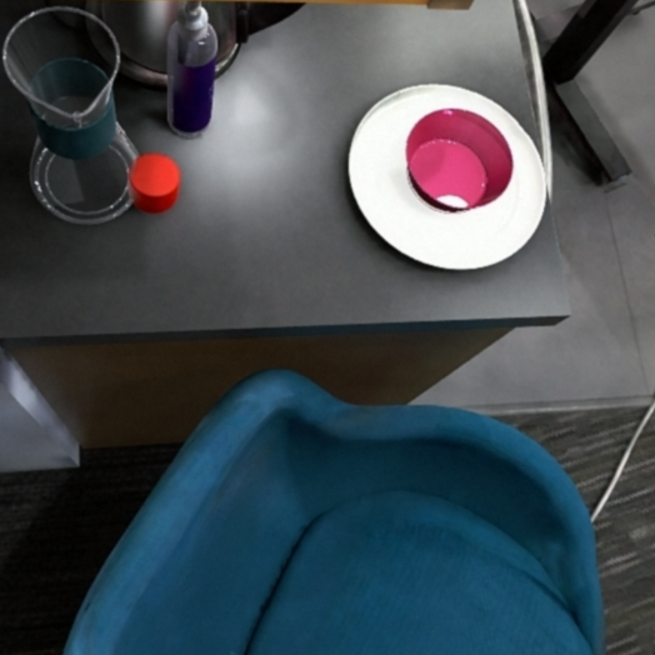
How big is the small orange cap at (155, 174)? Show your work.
Real size ≈ 6.1 cm
Edges: (155, 154), (155, 213)
Size in the image = 213 - 154 = 59 px
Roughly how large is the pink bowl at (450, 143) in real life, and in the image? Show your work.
Real size ≈ 12.0 cm
Edges: (406, 172), (509, 146)
Size in the image = √((509 - 406)² + (172 - 146)²) = 106 px
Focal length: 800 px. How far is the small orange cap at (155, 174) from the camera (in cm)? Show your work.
Depth = focal length × real size / size in the image = 800 × 6.1 / 59 = 82.7 cm
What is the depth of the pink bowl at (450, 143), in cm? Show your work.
Depth = focal length × real size / size in the image = 800 × 12.0 / 106 = 90.6 cm
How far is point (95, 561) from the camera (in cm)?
152.4
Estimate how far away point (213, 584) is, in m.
1.056
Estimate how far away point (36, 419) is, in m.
1.072
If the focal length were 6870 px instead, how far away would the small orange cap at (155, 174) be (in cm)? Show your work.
Depth = focal length × real size / size in the image = 6870 × 6.1 / 59 = 710.3 cm
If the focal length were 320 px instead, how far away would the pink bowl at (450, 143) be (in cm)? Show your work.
Depth = focal length × real size / size in the image = 320 × 12.0 / 106 = 36.2 cm
